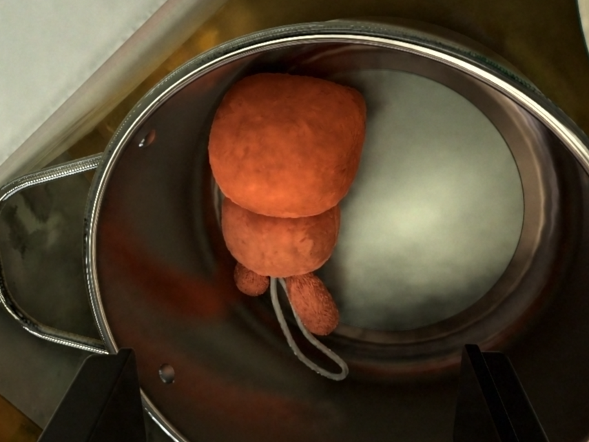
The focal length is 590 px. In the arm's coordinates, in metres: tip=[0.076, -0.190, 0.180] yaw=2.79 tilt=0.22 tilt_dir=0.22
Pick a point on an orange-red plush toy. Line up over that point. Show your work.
Orange-red plush toy: pixel (262, 163)
Going straight down, the gripper lands at: (353, 174)
Offset right in the image ≈ -0.019 m
Offset up in the image ≈ 0.019 m
Image right, in the arm's axes = (cos(yaw), sin(yaw)) = (cos(2.79), sin(2.79)) = (-0.939, 0.344)
Image up, in the arm's axes = (-sin(yaw), cos(yaw)) = (-0.344, -0.939)
Move = offset right · image right + offset up · image up = -0.019 · (-0.939, 0.344) + 0.019 · (-0.344, -0.939) = (0.011, -0.024) m
New position = tip + move = (0.076, -0.190) + (0.011, -0.024) = (0.087, -0.214) m
Distance to move = √(0.011² + (-0.024)²) = 0.026 m
Lined up before moving (within 0.02 m)? 0.026 ≥ 0.02, so no
